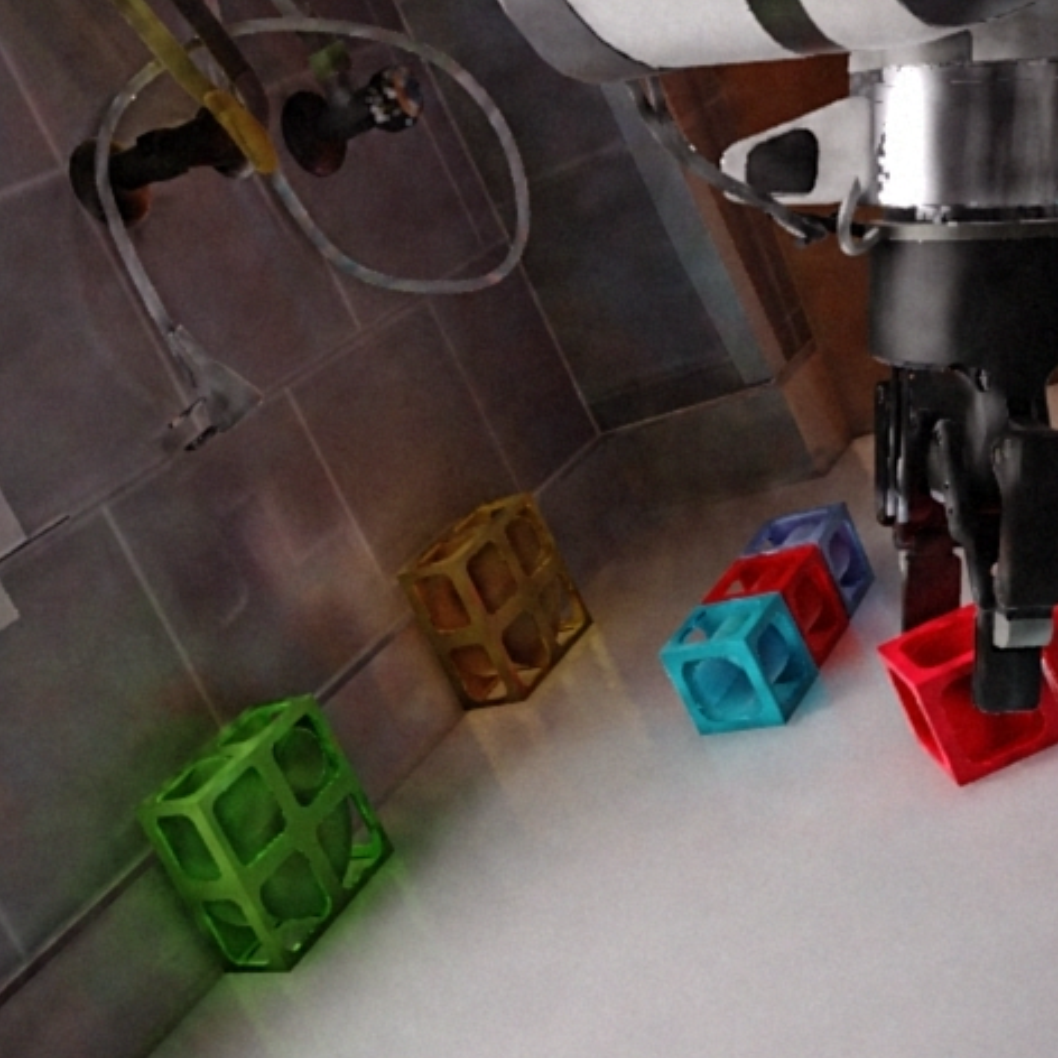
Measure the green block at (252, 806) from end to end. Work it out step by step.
Actual span ≈ 10.3 cm
Edge pixels: (214, 737), (323, 932)
Span in the image = √((323 − 214)² + (932 − 737)²) = 223 px
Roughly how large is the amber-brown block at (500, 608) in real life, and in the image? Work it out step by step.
Actual span ≈ 11.0 cm
Edge pixels: (457, 522), (539, 685)
Span in the image = √((539 − 457)² + (685 − 522)²) = 182 px
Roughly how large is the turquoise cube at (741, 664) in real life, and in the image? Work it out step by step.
Actual span ≈ 6.2 cm
Edge pixels: (679, 696), (799, 636)
Span in the image = √((799 − 679)² + (696 − 636)²) = 134 px
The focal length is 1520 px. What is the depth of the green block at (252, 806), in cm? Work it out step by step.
Distance from the camera = focal length × actual span ÷ span in the image = 1520 × 10.3 ÷ 223 = 70.2 cm
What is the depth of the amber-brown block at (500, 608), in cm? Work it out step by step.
Distance from the camera = focal length × actual span ÷ span in the image = 1520 × 11.0 ÷ 182 = 91.9 cm
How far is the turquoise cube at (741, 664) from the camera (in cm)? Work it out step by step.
Distance from the camera = focal length × actual span ÷ span in the image = 1520 × 6.2 ÷ 134 = 70.3 cm
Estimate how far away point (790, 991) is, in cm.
49.8
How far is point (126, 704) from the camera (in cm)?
72.1
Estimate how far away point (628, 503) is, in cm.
104.9
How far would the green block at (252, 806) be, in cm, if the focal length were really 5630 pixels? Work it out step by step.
Distance from the camera = focal length × actual span ÷ span in the image = 5630 × 10.3 ÷ 223 = 260.0 cm
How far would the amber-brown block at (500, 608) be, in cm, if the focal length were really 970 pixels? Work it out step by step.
Distance from the camera = focal length × actual span ÷ span in the image = 970 × 11.0 ÷ 182 = 58.6 cm
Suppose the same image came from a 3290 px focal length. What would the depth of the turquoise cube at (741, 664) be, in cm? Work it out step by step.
Distance from the camera = focal length × actual span ÷ span in the image = 3290 × 6.2 ÷ 134 = 152.2 cm
